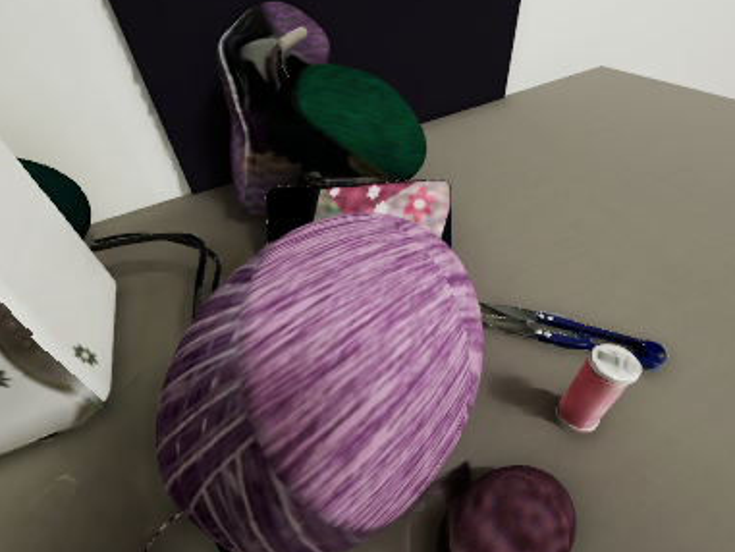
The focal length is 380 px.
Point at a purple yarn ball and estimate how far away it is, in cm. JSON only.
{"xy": [382, 375], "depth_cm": 13.5}
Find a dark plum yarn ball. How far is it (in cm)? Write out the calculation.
Position in the image: (500, 533)
Opposite edges: (440, 526), (576, 526)
Apparent size = 576 - 440 = 136 px
Actual size ≈ 5.7 cm
Depth = focal length * actual size / apparent size = 380 * 5.7 / 136 = 15.9 cm
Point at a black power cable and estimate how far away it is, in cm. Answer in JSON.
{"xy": [197, 292], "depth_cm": 25.8}
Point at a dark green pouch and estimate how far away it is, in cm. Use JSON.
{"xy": [367, 130], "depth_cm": 30.9}
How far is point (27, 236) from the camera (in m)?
0.233
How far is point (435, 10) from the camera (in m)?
0.436
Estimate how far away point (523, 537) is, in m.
0.156
